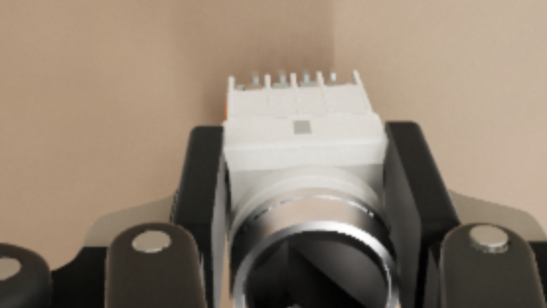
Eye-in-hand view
the surface at (384,2) observed depth ... 18 cm
Euclidean distance the surface at (415,131) to the surface at (403,54) ... 5 cm
range to the white switch at (309,281) ... 12 cm
camera-to-surface at (415,131) distance ... 14 cm
measured depth of the surface at (403,54) ... 19 cm
